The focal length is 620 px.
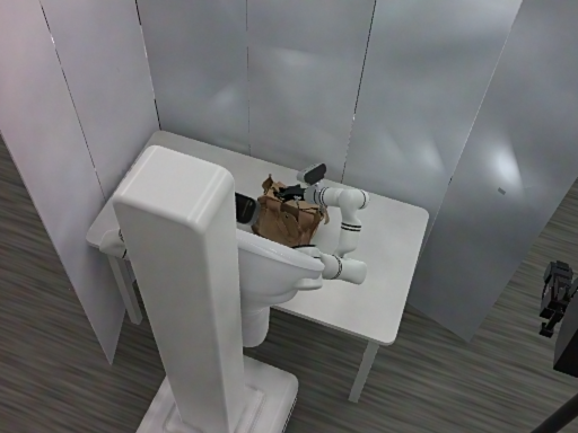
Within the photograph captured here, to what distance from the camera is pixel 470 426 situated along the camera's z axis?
2660 mm

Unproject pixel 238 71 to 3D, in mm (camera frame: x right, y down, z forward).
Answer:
(-180, -521, 2229)

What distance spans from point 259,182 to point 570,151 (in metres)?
1.127

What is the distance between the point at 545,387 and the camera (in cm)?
277.8

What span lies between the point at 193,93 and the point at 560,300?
1.544m

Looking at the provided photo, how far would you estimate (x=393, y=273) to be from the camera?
7.311ft

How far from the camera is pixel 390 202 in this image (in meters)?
2.417

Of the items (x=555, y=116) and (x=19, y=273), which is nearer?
(x=555, y=116)

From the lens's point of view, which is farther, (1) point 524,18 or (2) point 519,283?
(2) point 519,283

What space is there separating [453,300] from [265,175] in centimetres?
101.9

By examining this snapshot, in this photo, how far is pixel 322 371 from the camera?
277.7cm

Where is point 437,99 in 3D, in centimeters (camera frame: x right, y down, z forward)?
(48.0, -37.8, 200.8)

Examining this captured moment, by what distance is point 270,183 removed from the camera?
7.377 ft

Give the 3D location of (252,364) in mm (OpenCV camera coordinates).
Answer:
(-145, 587, 2455)

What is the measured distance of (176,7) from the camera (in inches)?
82.53

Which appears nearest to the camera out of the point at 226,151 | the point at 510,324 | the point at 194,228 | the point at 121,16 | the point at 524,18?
the point at 194,228

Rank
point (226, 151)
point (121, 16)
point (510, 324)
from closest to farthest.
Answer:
1. point (121, 16)
2. point (226, 151)
3. point (510, 324)

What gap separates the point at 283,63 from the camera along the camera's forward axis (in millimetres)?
2122

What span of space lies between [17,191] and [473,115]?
95.04 inches

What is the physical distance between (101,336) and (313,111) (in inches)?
49.86

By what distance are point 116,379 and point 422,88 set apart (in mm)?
1784

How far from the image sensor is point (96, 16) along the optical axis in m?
1.971

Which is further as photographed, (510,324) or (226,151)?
(510,324)
